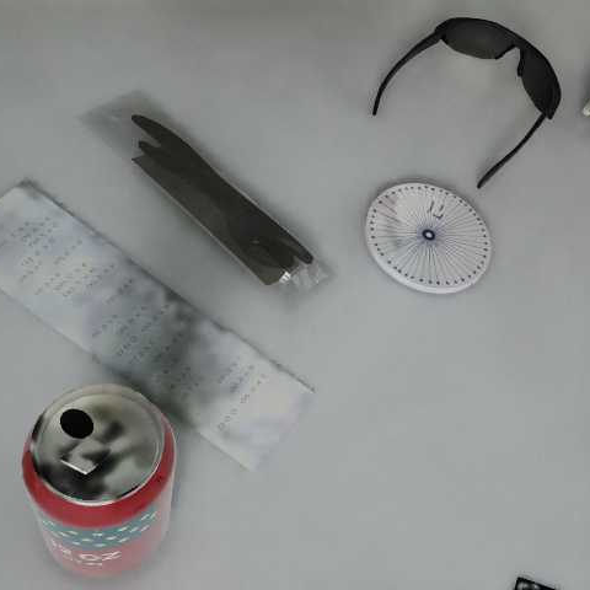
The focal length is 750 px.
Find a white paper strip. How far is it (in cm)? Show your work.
Location: (42, 234)
Edges: (98, 360), (157, 279)
Apparent span = sqrt((157 - 98)^2 + (360 - 279)^2) = 100 px
Actual span: about 7.0 cm
Distance from the camera = focal length * actual span / apparent span = 750 * 7.0 / 100 = 52.5 cm
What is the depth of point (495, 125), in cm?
69.3
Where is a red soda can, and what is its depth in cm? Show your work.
Location: (110, 507)
Edges: (21, 471), (171, 488)
Apparent span = sqrt((171 - 21)^2 + (488 - 471)^2) = 151 px
Actual span: about 6.4 cm
Distance from the camera = focal length * actual span / apparent span = 750 * 6.4 / 151 = 31.8 cm
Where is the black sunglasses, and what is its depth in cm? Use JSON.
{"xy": [538, 75], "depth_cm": 71.5}
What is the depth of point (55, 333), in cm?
47.5
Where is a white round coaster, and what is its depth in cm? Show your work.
Location: (407, 229)
Edges: (368, 209), (486, 267)
Apparent span = sqrt((486 - 368)^2 + (267 - 209)^2) = 131 px
Actual span: about 10.3 cm
Distance from the camera = focal length * actual span / apparent span = 750 * 10.3 / 131 = 59.0 cm
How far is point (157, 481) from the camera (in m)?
0.331
